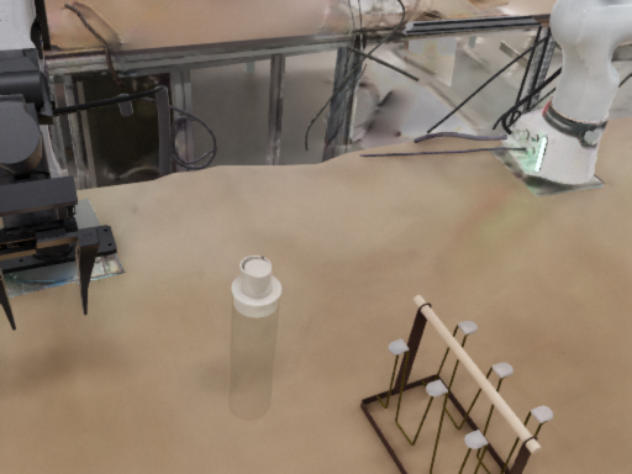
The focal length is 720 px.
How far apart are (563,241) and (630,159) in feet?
1.270

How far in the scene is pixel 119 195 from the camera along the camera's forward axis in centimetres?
133.8

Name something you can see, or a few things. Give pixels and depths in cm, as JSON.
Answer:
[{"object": "clear bottle", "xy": [246, 374], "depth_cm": 91.6}, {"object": "wire cup rack", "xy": [519, 465], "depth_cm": 80.8}]

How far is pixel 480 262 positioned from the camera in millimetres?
1280

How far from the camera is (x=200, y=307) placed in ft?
3.719

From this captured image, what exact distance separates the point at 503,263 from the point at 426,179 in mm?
270

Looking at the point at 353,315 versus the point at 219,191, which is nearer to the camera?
the point at 353,315

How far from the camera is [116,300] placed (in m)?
1.130

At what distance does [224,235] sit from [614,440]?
2.295ft

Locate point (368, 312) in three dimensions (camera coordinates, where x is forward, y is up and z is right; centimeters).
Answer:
(115.8, -12.2, 8.4)

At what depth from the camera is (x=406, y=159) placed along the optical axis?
1.520m

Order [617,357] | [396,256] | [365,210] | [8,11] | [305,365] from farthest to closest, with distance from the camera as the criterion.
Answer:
[365,210] → [396,256] → [617,357] → [305,365] → [8,11]

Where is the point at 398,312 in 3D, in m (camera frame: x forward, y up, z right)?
(1.164, -0.122, 0.132)

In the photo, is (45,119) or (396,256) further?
(396,256)

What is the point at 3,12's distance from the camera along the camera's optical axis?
0.845 metres

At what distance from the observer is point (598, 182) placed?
4.964 ft

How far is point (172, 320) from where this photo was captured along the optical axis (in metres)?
1.108

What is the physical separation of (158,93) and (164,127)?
2.85 inches
